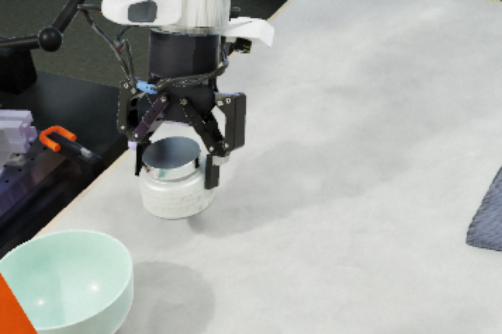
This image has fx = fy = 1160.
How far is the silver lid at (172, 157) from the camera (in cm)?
124.0
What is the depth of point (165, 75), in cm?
120.2
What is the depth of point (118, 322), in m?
1.132
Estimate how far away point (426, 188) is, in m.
1.286
